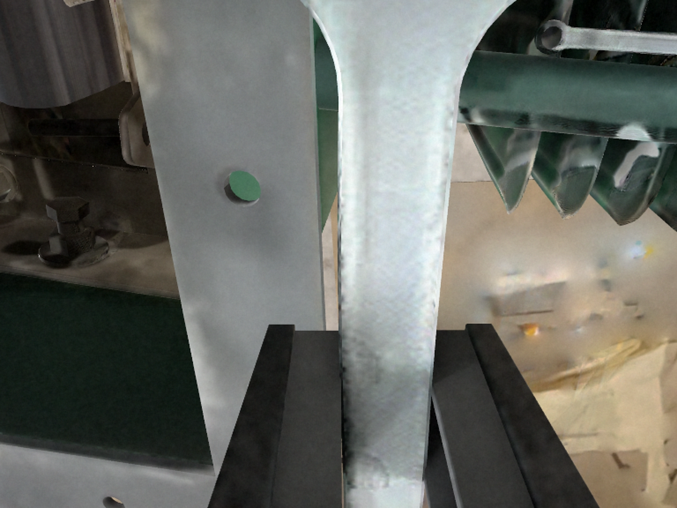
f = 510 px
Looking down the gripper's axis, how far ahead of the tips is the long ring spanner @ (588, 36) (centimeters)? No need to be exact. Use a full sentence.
For the fingertips to be even with the long ring spanner @ (588, 36), the arm must advance 28 centimeters.
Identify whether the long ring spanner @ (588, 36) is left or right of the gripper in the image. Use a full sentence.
The lateral correction needed for the long ring spanner @ (588, 36) is to the right.
